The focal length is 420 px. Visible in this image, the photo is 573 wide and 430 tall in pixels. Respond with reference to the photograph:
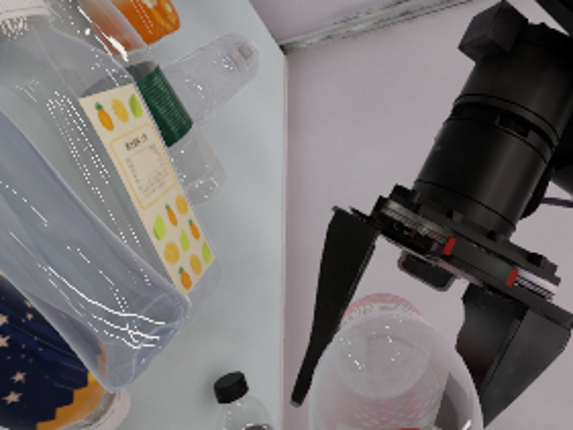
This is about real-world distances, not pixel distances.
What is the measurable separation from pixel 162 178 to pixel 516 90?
0.227 m

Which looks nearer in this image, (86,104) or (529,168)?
(529,168)

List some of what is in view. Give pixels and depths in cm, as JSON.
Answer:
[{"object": "clear plastic bottle", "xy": [394, 373], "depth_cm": 12.2}]

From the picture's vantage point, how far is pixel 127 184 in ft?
0.897

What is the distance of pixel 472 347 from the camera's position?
0.186m

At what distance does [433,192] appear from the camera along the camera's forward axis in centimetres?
19.5

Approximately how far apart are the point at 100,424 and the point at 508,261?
256 mm

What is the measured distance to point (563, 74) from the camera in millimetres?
181

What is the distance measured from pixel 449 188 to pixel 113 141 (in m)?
0.195

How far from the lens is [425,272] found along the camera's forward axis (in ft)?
0.967

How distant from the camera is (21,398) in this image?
235mm

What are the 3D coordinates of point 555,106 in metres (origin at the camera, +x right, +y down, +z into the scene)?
(0.131, -0.052, 0.182)

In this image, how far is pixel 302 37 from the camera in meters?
0.801

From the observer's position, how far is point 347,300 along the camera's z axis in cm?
17.1

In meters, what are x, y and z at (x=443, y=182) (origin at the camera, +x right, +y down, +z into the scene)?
(0.077, -0.016, 0.192)

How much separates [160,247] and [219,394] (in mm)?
198

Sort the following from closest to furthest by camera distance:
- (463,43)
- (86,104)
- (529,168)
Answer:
(529,168) → (463,43) → (86,104)

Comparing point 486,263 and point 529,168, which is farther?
point 529,168
